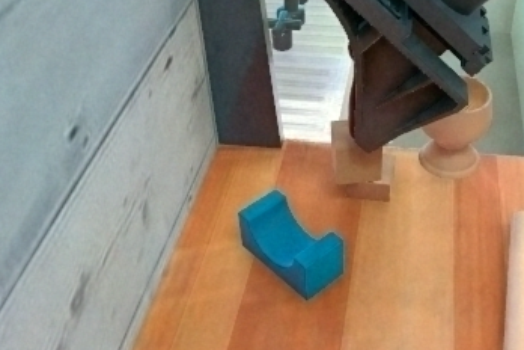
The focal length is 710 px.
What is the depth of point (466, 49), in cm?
36.2
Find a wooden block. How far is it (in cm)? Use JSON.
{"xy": [372, 189], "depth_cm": 45.7}
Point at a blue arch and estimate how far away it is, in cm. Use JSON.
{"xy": [294, 254], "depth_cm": 41.1}
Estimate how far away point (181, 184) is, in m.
0.435
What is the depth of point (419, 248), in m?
0.432
